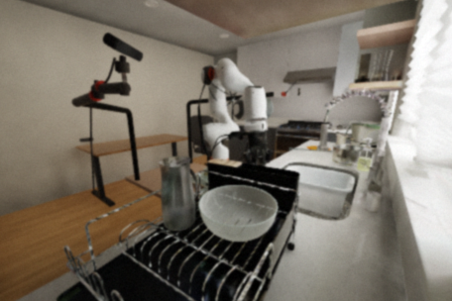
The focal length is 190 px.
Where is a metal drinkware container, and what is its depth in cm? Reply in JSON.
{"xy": [177, 215], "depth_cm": 43.9}
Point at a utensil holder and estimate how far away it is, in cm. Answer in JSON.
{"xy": [257, 174], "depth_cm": 56.9}
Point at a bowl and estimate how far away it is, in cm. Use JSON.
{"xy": [220, 209], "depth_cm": 51.9}
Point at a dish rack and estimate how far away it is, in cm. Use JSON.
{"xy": [197, 296], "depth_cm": 34.0}
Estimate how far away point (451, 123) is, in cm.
42.6
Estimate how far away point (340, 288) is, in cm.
40.9
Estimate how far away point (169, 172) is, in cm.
40.9
